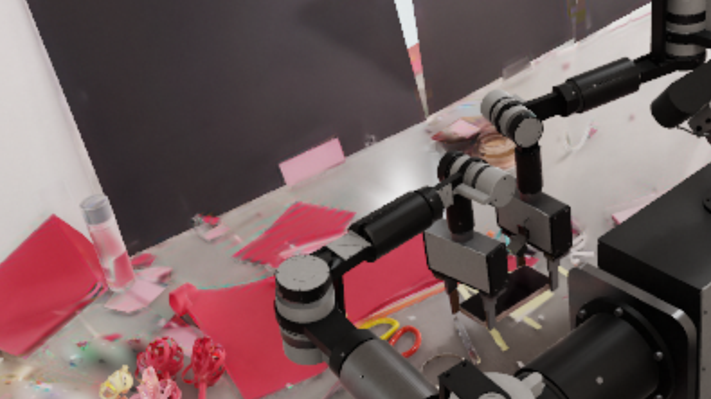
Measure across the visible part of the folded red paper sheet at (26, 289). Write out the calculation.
Physical size ≈ 17.9 cm
Edge pixels: (0, 263), (63, 326)
Size in the image = √((63 − 0)² + (326 − 263)²) = 89 px
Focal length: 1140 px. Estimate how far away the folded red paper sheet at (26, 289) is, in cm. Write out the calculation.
Distance from the camera = focal length × physical size ÷ size in the image = 1140 × 17.9 ÷ 89 = 229.3 cm
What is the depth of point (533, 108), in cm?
185.9
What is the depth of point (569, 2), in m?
2.807
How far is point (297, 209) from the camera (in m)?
2.421
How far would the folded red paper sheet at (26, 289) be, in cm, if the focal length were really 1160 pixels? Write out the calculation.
Distance from the camera = focal length × physical size ÷ size in the image = 1160 × 17.9 ÷ 89 = 233.3 cm
